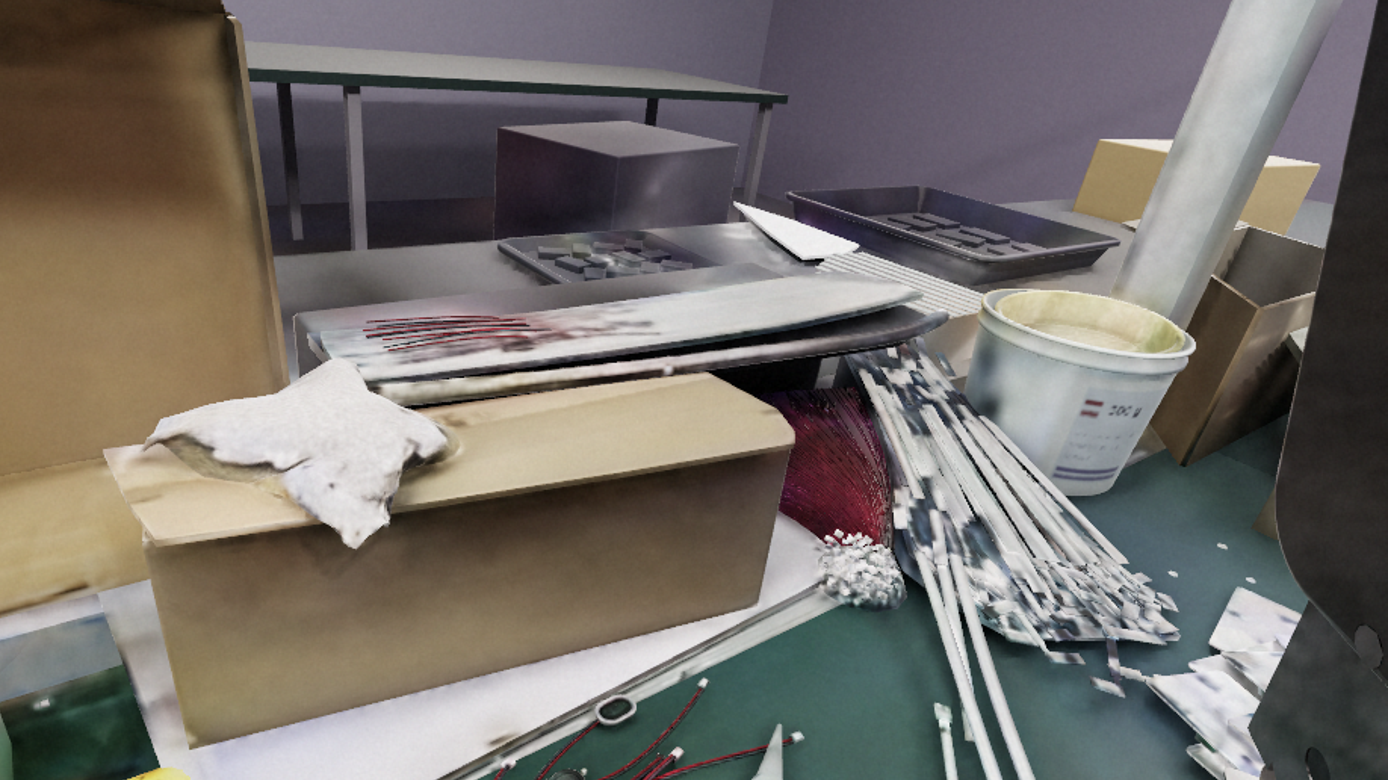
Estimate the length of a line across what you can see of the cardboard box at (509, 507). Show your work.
True size ≈ 24.0 cm
Opposite edges: (154, 598), (795, 435)
Size in the image = sqrt((795 - 154)^2 + (598 - 435)^2) = 661 px
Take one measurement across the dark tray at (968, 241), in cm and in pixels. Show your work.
True size ≈ 39.5 cm
Opposite edges: (786, 192), (1072, 269)
Size in the image = sqrt((1072 - 786)^2 + (269 - 192)^2) = 296 px
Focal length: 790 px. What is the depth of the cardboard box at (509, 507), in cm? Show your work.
Distance = focal length * true size / size in the image = 790 * 24.0 / 661 = 28.7 cm
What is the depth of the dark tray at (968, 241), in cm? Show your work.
Distance = focal length * true size / size in the image = 790 * 39.5 / 296 = 105.4 cm
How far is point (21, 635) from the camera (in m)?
0.325
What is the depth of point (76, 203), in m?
0.300
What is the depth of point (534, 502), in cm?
29.6
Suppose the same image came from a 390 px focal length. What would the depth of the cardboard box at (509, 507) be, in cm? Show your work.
Distance = focal length * true size / size in the image = 390 * 24.0 / 661 = 14.2 cm
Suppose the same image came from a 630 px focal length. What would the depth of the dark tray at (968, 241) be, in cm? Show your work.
Distance = focal length * true size / size in the image = 630 * 39.5 / 296 = 84.1 cm
